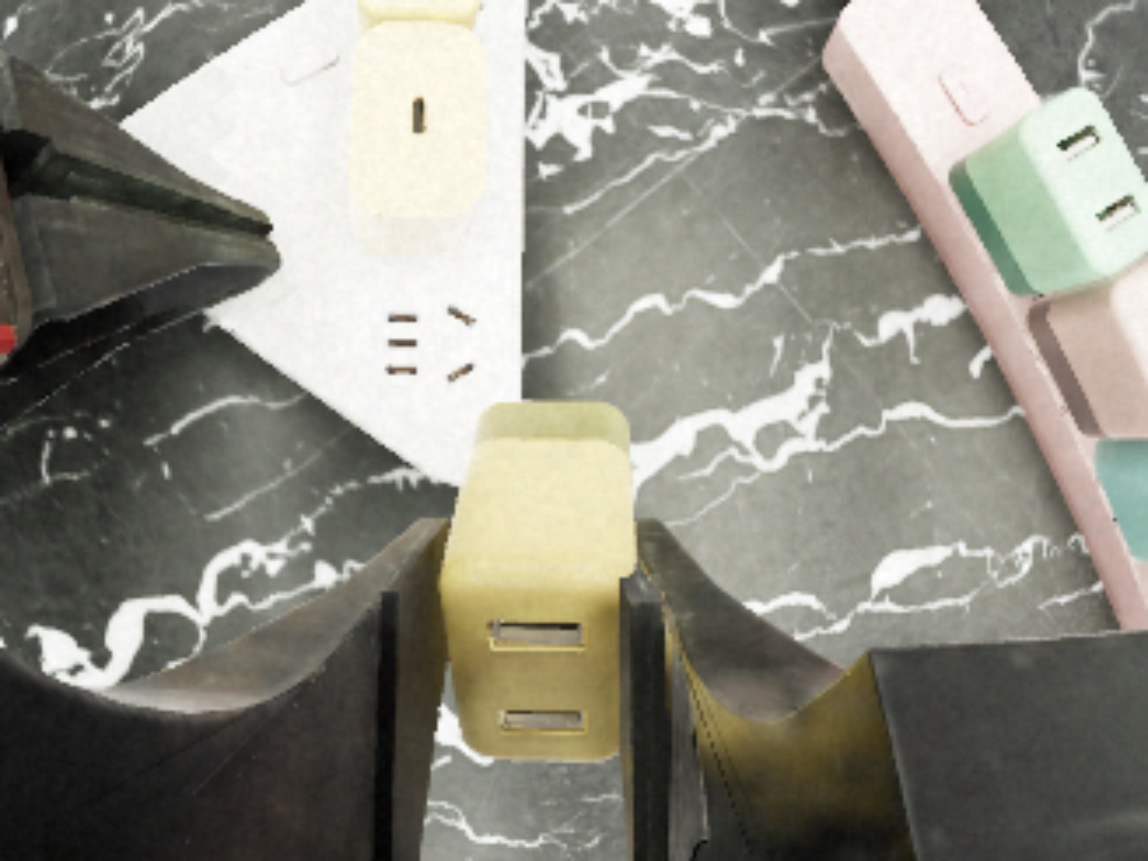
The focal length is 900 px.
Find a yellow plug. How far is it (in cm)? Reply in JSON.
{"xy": [540, 694], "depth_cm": 12.4}
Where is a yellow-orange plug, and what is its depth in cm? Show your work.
Location: (400, 99)
Opposite edges: (350, 140), (486, 140)
Apparent size = 486 - 350 = 136 px
Physical size: about 2.7 cm
Distance = focal length * physical size / apparent size = 900 * 2.7 / 136 = 17.9 cm
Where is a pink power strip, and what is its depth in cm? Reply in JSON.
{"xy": [915, 43], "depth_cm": 22.2}
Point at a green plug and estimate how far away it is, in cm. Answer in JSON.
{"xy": [1037, 236], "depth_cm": 19.1}
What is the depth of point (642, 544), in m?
0.128
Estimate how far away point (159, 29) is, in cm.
24.8
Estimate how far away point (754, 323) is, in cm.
24.8
